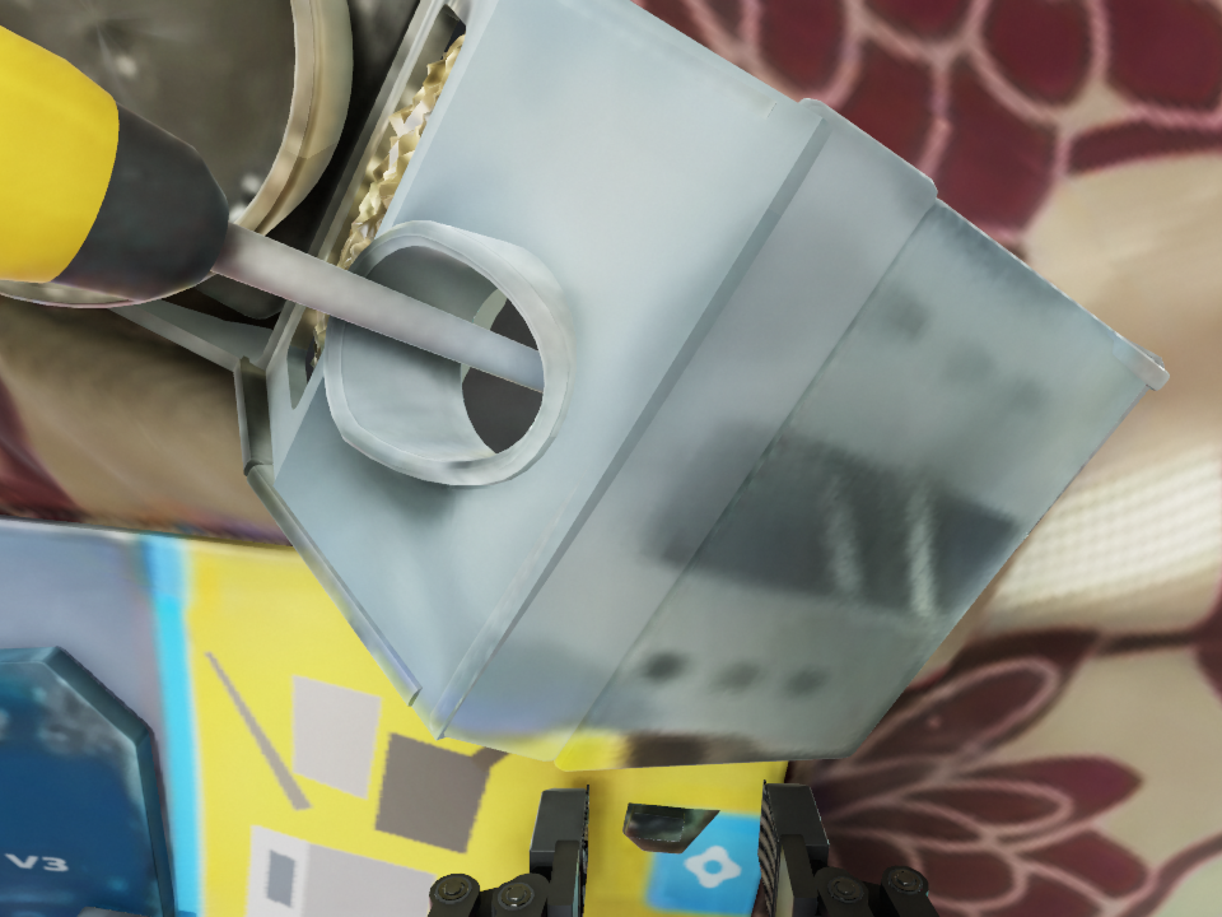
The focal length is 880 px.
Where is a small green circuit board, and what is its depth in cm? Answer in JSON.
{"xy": [648, 825], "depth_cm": 18.2}
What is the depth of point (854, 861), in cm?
19.8
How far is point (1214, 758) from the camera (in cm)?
19.2
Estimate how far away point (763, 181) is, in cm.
7.0
